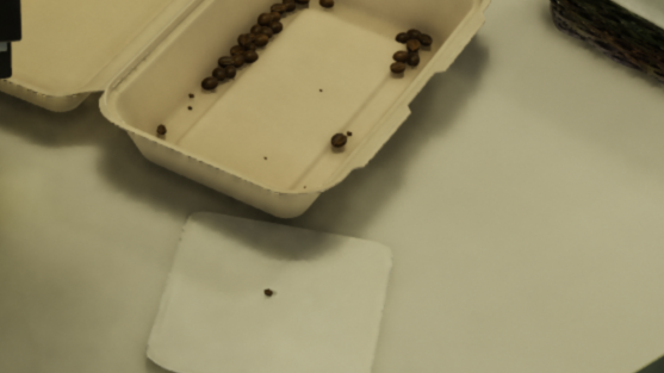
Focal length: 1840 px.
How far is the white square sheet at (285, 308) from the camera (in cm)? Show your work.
True span ≈ 12.1 cm
Edges: (164, 287), (380, 326)
Apparent span = √((380 − 164)² + (326 − 287)²) = 219 px
Distance from the camera = focal length × true span / apparent span = 1840 × 12.1 / 219 = 101.7 cm
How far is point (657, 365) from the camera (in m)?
1.008
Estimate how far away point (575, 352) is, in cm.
100.4
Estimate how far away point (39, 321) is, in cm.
100.8
